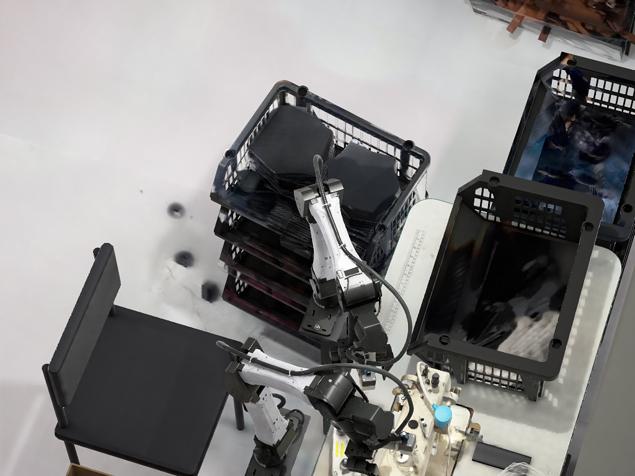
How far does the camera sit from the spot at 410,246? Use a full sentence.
Along the camera's viewing axis, the spot at 410,246 is 484 cm out.

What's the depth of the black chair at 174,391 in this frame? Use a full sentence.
From the lens, the black chair at 174,391 is about 498 cm away.

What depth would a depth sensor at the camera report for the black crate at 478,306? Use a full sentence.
Relative to the camera, the black crate at 478,306 sits at a depth of 473 cm.

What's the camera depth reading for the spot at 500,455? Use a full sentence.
The distance from the camera to the spot at 500,455 is 457 cm.

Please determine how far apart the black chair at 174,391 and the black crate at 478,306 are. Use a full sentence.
Measured in 3D, the distance from the black chair at 174,391 to the black crate at 478,306 is 80 cm.

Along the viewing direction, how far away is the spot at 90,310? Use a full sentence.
The z-distance from the camera to the spot at 90,310 is 474 cm.

